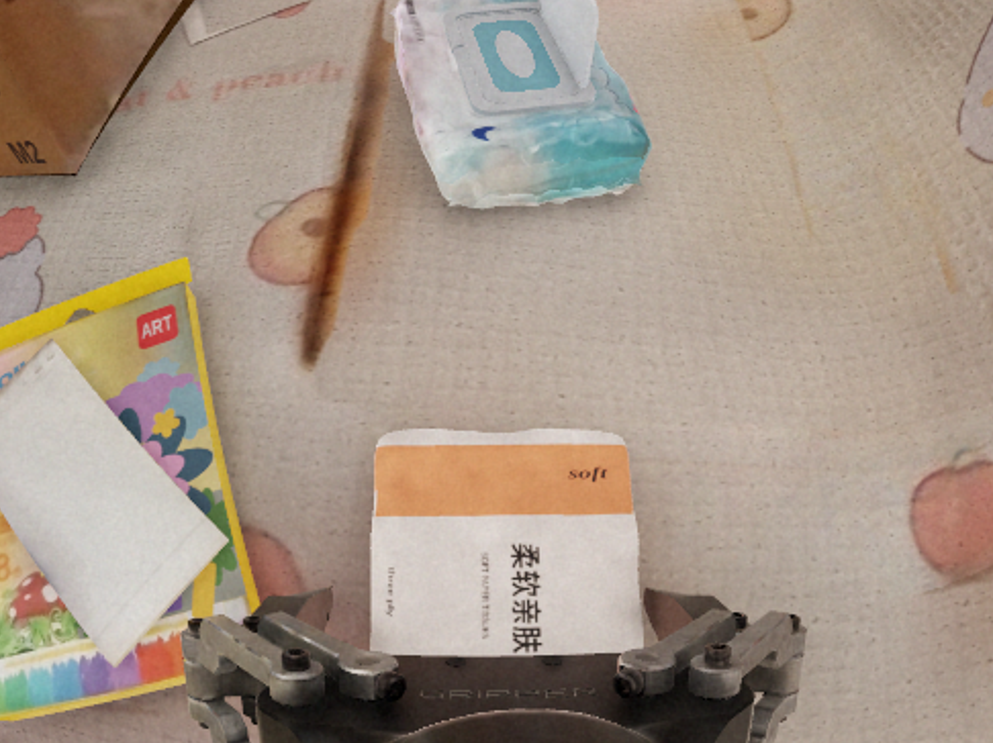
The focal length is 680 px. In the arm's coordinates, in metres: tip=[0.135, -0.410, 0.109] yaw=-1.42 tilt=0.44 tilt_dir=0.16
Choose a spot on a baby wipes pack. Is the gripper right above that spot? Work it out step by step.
Baby wipes pack: at (538, 117)
Going straight down, the gripper lands at: (485, 596)
Offset right in the image ≈ 0.027 m
Offset up in the image ≈ 0.211 m
Image right, in the arm's axes = (cos(yaw), sin(yaw)) = (cos(-1.42), sin(-1.42)) = (0.150, -0.989)
Image up, in the arm's axes = (-sin(yaw), cos(yaw)) = (0.989, 0.150)
Move = offset right × image right + offset up × image up = 0.027 × (0.150, -0.989) + 0.211 × (0.989, 0.150) = (0.213, 0.005) m
Target = tip + move = (0.135, -0.410) + (0.213, 0.005) = (0.348, -0.405) m
Length of the move = √(0.213² + 0.005²) = 0.213 m
Lined up (within 0.02 m)? 0.213 ≥ 0.02, so no
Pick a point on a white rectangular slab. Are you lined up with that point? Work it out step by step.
White rectangular slab: at (64, 468)
Going straight down, the gripper lands at: (485, 596)
Offset right in the image ≈ -0.172 m
Offset up in the image ≈ 0.039 m
Image right, in the arm's axes = (cos(yaw), sin(yaw)) = (cos(-1.42), sin(-1.42)) = (0.150, -0.989)
Image up, in the arm's axes = (-sin(yaw), cos(yaw)) = (0.989, 0.150)
Move = offset right × image right + offset up × image up = -0.172 × (0.150, -0.989) + 0.039 × (0.989, 0.150) = (0.013, 0.176) m
Target = tip + move = (0.135, -0.410) + (0.013, 0.176) = (0.148, -0.234) m
Length of the move = √(0.013² + 0.176²) = 0.176 m
Lined up (within 0.02 m)? 0.176 ≥ 0.02, so no
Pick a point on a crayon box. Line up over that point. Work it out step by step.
Crayon box: at (174, 403)
Going straight down, the gripper lands at: (485, 596)
Offset right in the image ≈ -0.128 m
Offset up in the image ≈ 0.072 m
Image right, in the arm's axes = (cos(yaw), sin(yaw)) = (cos(-1.42), sin(-1.42)) = (0.150, -0.989)
Image up, in the arm's axes = (-sin(yaw), cos(yaw)) = (0.989, 0.150)
Move = offset right × image right + offset up × image up = -0.128 × (0.150, -0.989) + 0.072 × (0.989, 0.150) = (0.052, 0.137) m
Target = tip + move = (0.135, -0.410) + (0.052, 0.137) = (0.187, -0.273) m
Length of the move = √(0.052² + 0.137²) = 0.147 m
Lined up already (within 0.02 m)? 0.147 ≥ 0.02, so no
